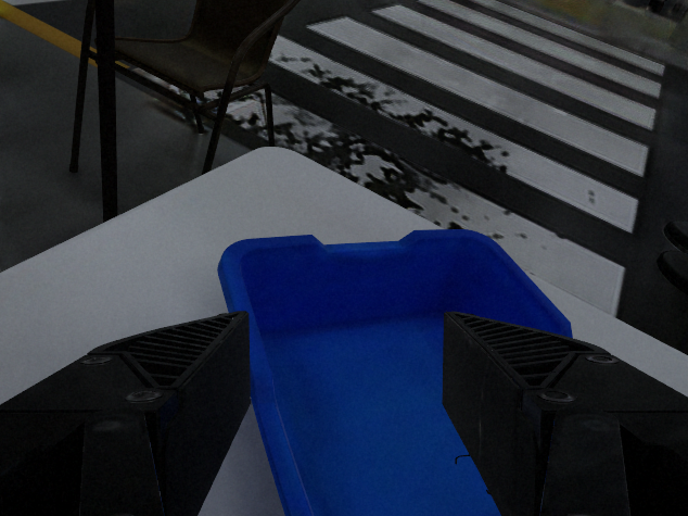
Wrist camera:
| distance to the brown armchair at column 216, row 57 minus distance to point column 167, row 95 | 247 mm |
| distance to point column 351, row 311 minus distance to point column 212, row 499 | 126 mm |
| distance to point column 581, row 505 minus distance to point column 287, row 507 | -200 mm |
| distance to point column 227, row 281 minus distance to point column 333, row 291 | -80 mm |
